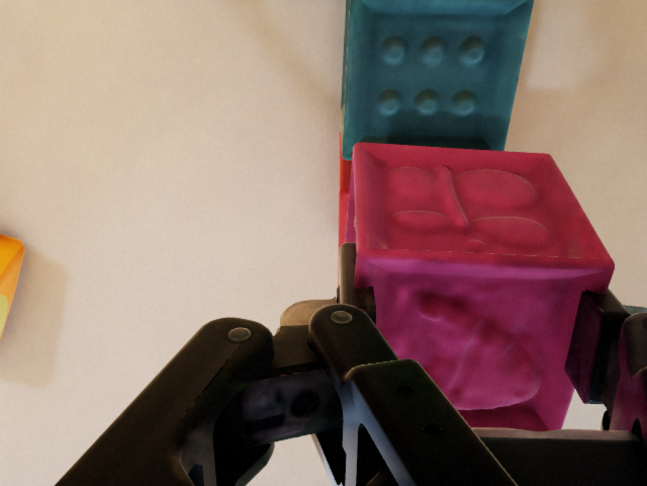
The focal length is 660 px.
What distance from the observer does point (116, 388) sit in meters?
0.354

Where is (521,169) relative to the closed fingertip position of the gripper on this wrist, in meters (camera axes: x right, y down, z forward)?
(0.019, -0.029, 0.006)

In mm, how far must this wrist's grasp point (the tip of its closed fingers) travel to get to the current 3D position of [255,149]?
132

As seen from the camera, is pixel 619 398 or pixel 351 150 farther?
pixel 351 150

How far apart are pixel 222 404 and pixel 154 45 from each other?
188 mm

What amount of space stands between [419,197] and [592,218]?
0.164 meters

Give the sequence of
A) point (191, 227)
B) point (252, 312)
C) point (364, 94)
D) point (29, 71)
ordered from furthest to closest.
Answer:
point (252, 312) → point (191, 227) → point (29, 71) → point (364, 94)

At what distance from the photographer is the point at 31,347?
339mm

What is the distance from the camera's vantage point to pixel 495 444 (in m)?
0.096

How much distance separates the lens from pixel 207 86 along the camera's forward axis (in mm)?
264

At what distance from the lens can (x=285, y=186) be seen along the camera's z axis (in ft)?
0.943

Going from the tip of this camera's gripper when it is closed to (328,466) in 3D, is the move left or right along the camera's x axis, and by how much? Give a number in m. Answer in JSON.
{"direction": "left", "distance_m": 0.033}

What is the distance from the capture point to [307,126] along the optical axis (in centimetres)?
27.2

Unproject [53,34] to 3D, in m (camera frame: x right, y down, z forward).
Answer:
(-0.104, -0.080, 0.253)

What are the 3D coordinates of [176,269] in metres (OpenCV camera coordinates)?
(-0.069, 0.013, 0.312)

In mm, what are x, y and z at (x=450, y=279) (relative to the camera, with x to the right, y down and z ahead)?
(28, 8, 143)

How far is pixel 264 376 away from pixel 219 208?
18.5 cm

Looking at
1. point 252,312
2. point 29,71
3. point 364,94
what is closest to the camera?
point 364,94

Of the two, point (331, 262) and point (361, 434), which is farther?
point (331, 262)

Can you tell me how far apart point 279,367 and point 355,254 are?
0.045 meters

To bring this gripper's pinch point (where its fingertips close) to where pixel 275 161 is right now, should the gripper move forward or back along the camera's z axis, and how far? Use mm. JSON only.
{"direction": "forward", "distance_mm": 109}

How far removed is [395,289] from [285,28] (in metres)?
0.143

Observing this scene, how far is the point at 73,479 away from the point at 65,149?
0.221 metres

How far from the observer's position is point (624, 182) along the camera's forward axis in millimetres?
285

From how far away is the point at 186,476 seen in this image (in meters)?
0.085

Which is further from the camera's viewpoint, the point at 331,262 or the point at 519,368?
the point at 331,262

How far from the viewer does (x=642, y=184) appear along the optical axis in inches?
11.22
